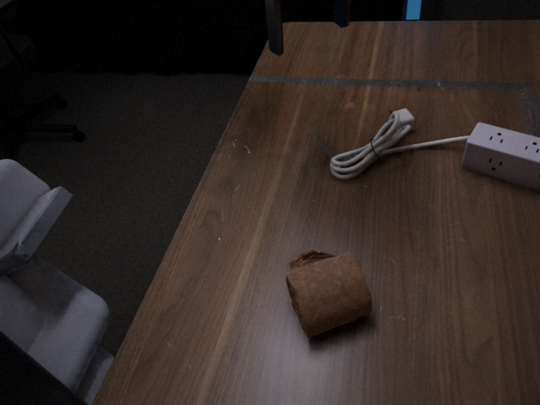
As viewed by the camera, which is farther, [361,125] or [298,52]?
[298,52]

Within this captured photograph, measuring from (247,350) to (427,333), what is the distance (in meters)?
0.19

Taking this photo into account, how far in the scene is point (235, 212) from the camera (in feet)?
2.07

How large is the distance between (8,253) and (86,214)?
133.1 cm

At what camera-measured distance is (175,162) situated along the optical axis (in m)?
2.07

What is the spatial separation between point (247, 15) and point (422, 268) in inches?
77.67

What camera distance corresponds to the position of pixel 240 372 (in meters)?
0.48

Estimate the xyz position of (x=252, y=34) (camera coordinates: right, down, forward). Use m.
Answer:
(-0.086, -0.835, 2.296)

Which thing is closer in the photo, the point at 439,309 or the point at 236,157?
the point at 439,309

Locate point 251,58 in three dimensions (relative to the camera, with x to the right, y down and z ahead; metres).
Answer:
(-0.097, -0.749, 2.391)

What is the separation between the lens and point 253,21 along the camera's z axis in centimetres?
224.6

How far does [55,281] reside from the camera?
768 mm

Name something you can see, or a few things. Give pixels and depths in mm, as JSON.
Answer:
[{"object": "tan bandage wrap", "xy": [336, 303], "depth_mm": 461}, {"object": "white power strip", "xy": [497, 153], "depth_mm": 580}]

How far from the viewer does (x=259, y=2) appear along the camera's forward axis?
2163 mm

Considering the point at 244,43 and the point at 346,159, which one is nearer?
the point at 346,159

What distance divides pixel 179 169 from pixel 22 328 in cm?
137.9

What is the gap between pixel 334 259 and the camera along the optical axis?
0.48 m

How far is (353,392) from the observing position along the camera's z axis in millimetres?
448
